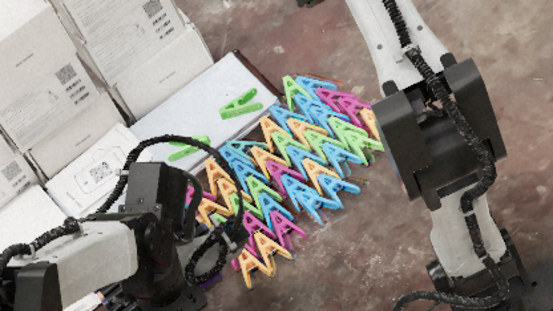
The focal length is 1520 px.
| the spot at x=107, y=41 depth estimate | 1.87 m |
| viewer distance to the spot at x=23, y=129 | 1.86 m |
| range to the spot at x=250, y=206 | 1.82 m |
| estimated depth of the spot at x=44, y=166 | 1.92 m |
